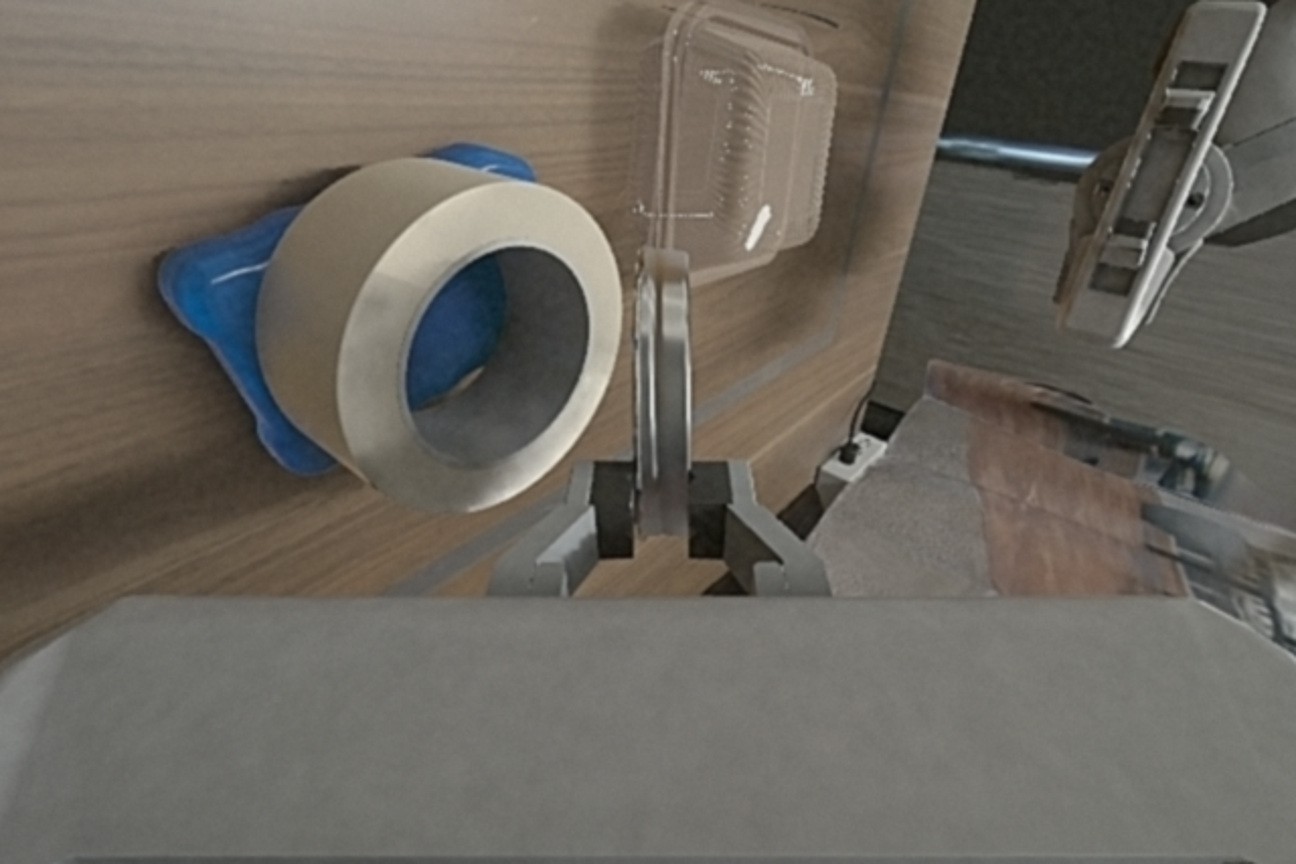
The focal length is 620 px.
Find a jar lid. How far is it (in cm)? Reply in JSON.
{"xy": [665, 330], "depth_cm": 14.3}
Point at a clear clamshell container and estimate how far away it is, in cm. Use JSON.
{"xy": [713, 65], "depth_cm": 27.9}
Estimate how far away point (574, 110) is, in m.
0.292
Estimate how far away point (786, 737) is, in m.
0.084
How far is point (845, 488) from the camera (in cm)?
78.0
